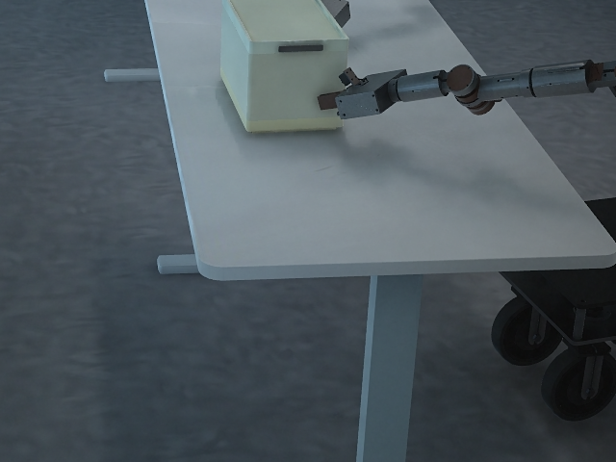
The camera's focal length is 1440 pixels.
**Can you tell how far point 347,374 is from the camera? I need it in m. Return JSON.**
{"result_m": 3.51}

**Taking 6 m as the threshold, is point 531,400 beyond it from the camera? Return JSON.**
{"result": false}

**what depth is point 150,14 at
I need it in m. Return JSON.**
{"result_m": 3.37}

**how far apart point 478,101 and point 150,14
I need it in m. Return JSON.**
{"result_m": 1.07}

